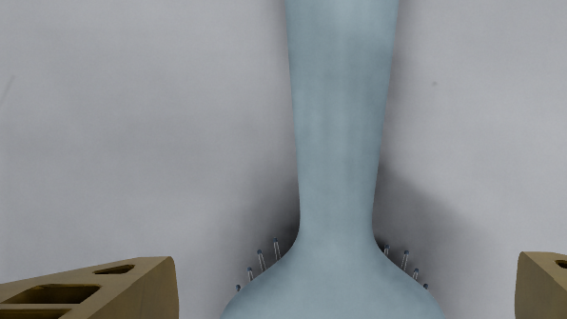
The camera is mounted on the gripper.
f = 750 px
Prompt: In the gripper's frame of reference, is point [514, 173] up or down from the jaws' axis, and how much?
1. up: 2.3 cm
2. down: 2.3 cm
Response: 2

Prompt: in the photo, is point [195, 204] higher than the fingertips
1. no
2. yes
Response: 2

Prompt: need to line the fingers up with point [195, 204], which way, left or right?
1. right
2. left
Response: 2

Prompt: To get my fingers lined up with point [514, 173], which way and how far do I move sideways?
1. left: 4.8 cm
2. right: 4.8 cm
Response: 2

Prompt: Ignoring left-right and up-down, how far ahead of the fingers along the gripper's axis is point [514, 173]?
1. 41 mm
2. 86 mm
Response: 2

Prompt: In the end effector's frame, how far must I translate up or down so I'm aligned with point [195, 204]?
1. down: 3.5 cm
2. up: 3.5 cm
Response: 1

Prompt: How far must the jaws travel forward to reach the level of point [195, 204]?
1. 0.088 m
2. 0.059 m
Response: 1

